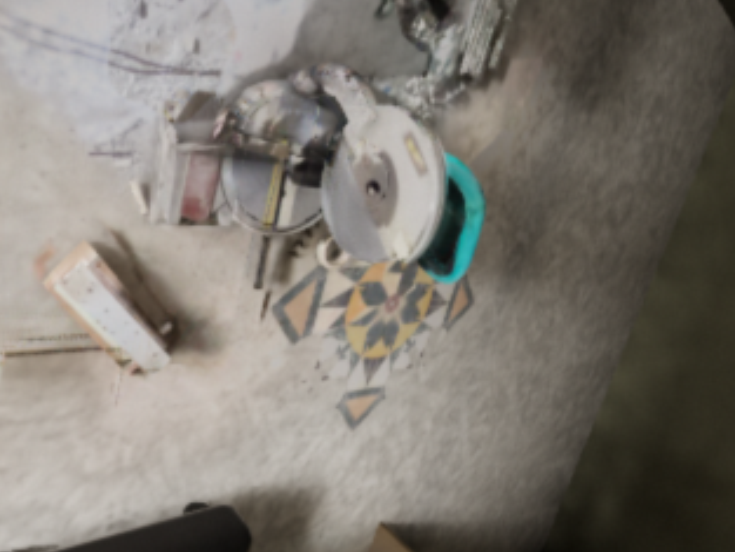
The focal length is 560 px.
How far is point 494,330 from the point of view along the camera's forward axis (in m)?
2.269

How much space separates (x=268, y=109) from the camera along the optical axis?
1.152 meters

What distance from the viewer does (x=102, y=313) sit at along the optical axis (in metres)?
1.064

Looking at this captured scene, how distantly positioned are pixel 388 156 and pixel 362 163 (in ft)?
0.196

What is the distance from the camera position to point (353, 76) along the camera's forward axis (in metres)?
1.062

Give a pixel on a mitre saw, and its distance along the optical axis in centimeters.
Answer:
(275,172), 122.4 centimeters

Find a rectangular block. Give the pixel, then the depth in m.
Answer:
[99, 292], 1.045 m

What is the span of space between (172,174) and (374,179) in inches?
15.54

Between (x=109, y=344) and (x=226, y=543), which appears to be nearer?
(x=109, y=344)

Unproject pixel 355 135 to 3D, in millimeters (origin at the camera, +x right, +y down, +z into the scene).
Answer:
(-22, -273, 1064)

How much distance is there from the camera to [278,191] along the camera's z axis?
1.247 meters

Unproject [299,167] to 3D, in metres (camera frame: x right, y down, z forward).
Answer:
(-0.148, -0.241, 1.229)

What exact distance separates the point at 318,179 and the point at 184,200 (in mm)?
307

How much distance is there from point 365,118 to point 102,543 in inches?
40.67

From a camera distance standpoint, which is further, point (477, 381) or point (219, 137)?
point (477, 381)

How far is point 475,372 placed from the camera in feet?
7.523

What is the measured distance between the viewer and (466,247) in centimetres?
99.4

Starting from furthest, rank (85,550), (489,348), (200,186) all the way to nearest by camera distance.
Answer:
1. (489,348)
2. (85,550)
3. (200,186)

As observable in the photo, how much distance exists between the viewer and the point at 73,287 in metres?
1.011
